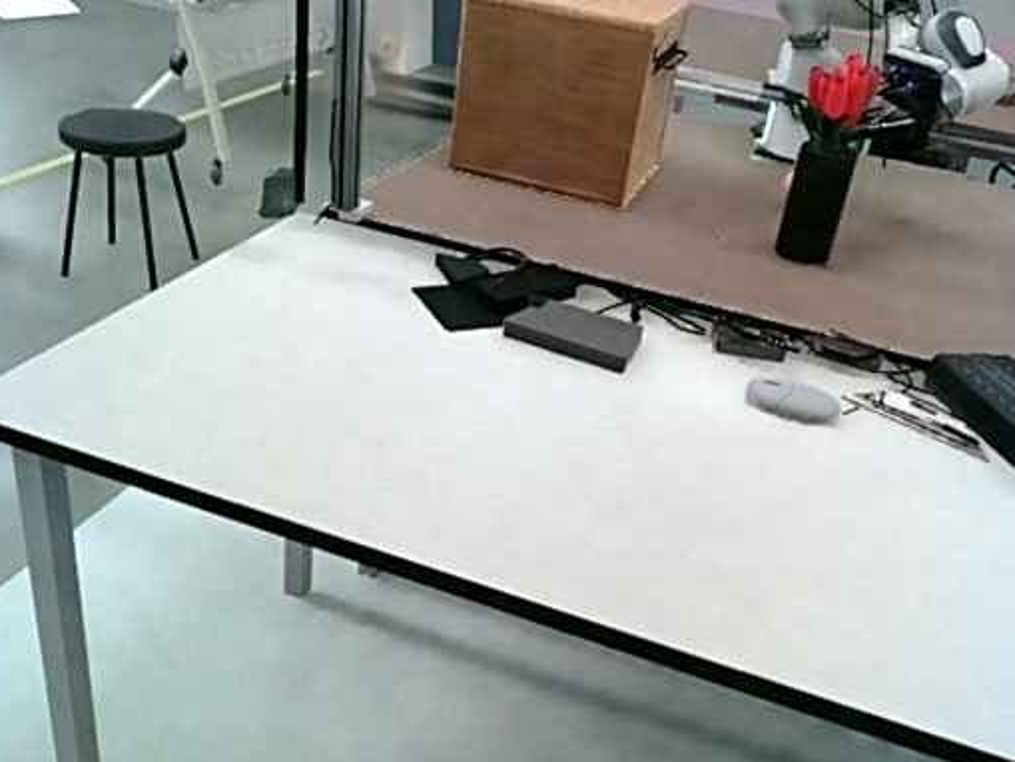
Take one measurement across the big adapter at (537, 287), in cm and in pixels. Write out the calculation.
True size ≈ 15.9 cm
Edges: (474, 298), (576, 281)
Size in pixels = √((576 - 474)² + (298 - 281)²) = 103 px
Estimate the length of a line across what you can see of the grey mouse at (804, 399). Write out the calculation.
True size ≈ 12.0 cm
Edges: (747, 385), (841, 409)
Size in pixels = √((841 - 747)² + (409 - 385)²) = 97 px
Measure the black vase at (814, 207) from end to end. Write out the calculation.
True size ≈ 19.9 cm
Edges: (800, 262), (830, 147)
Size in pixels = √((830 - 800)² + (262 - 147)²) = 119 px
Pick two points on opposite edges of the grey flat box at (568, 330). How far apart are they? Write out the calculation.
True size ≈ 17.6 cm
Edges: (514, 313), (636, 351)
Size in pixels = √((636 - 514)² + (351 - 313)²) = 128 px
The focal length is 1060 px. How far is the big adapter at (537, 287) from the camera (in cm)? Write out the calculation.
Distance from the camera = focal length × true size / size in pixels = 1060 × 15.9 / 103 = 163.6 cm
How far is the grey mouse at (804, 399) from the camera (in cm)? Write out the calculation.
Distance from the camera = focal length × true size / size in pixels = 1060 × 12.0 / 97 = 131.1 cm
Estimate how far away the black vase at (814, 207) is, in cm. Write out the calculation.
Distance from the camera = focal length × true size / size in pixels = 1060 × 19.9 / 119 = 177.3 cm
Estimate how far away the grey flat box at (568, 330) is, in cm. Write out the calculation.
Distance from the camera = focal length × true size / size in pixels = 1060 × 17.6 / 128 = 145.8 cm
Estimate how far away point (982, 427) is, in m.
1.36
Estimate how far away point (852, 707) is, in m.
0.91
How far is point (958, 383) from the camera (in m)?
1.40
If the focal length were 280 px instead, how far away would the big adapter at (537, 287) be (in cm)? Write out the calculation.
Distance from the camera = focal length × true size / size in pixels = 280 × 15.9 / 103 = 43.2 cm
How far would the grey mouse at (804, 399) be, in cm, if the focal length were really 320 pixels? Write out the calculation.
Distance from the camera = focal length × true size / size in pixels = 320 × 12.0 / 97 = 39.6 cm
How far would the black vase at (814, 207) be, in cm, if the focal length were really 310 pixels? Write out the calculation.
Distance from the camera = focal length × true size / size in pixels = 310 × 19.9 / 119 = 51.8 cm
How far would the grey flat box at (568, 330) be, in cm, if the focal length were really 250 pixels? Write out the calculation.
Distance from the camera = focal length × true size / size in pixels = 250 × 17.6 / 128 = 34.4 cm
